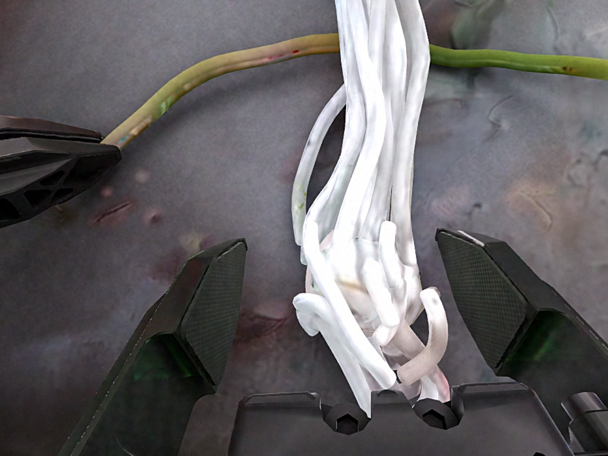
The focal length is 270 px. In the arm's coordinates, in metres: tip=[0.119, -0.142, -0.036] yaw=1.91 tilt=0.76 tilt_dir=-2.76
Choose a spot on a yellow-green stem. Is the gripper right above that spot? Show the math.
Yellow-green stem: at (157, 109)
Spot straight below the gripper: (342, 244)
Error right in the image: about -0.081 m
Error up in the image: about 0.064 m
Image right, in the arm's axes = (cos(yaw), sin(yaw)) = (cos(1.91), sin(1.91)) = (-0.333, 0.943)
Image up, in the arm's axes = (-sin(yaw), cos(yaw)) = (-0.943, -0.333)
Move = error right * image right + error up * image up = -0.081 * (-0.333, 0.943) + 0.064 * (-0.943, -0.333) = (-0.033, -0.098) m
Target = tip + move = (0.119, -0.142) + (-0.033, -0.098) = (0.086, -0.240) m
Length of the move = sqrt((-0.033)^2 + (-0.098)^2) = 0.103 m
Lined up (within 0.02 m)? 0.103 >= 0.02, so no
